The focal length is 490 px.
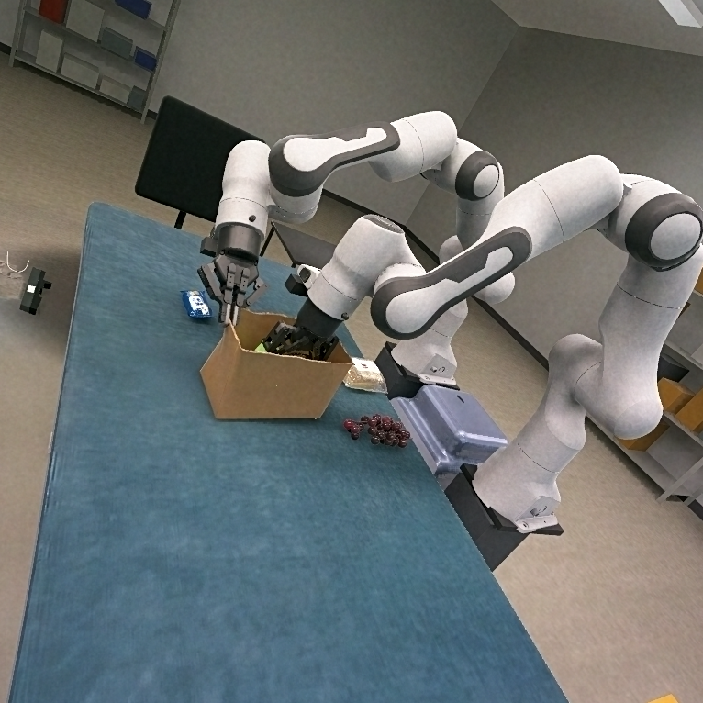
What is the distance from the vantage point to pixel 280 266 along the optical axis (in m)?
1.620

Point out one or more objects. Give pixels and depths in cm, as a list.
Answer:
- blue snack packet (193, 299): 109.8 cm
- dark red grapes (392, 430): 103.9 cm

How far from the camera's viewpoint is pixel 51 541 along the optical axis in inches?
21.78

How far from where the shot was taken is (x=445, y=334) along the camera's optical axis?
1369 mm

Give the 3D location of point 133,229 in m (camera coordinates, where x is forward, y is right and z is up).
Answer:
(1.308, -0.582, 0.325)

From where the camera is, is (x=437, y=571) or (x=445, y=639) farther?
(x=437, y=571)

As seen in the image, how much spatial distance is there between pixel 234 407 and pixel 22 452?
1018 millimetres

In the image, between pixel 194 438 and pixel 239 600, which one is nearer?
pixel 239 600

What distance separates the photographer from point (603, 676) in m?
1.891

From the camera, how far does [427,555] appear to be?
2.731ft

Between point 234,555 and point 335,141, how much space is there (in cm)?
67.0

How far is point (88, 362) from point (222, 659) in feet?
1.697

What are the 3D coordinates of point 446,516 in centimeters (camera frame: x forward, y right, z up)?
(94.9, 18.4, -31.9)

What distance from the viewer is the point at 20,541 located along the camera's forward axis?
1266mm

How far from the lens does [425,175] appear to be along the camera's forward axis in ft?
3.670

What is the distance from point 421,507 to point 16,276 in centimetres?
209.5

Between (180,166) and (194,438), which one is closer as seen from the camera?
(194,438)

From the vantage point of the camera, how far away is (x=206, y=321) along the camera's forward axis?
110.7 cm
